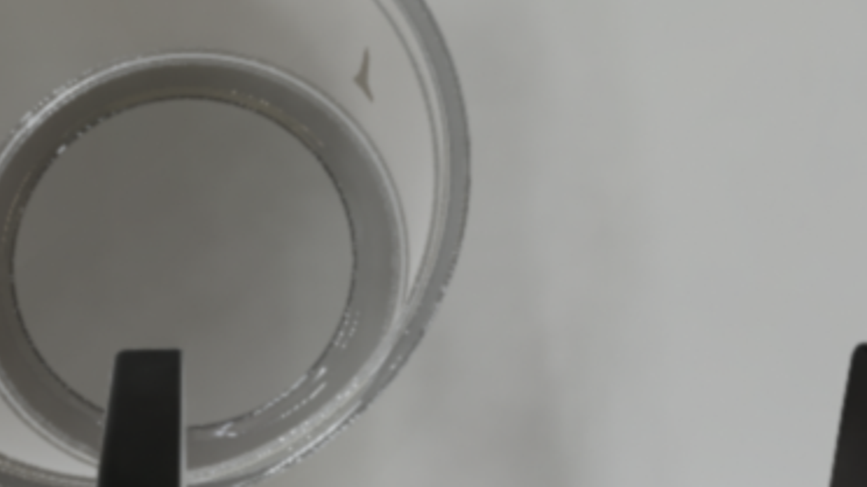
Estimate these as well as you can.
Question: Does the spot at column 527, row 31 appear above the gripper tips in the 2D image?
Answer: Yes.

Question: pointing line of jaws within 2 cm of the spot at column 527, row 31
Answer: No.

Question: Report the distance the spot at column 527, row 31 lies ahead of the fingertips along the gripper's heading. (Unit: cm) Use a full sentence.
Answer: Along the tool axis, the spot at column 527, row 31 sits beyond the tool tip by 18.0 cm.

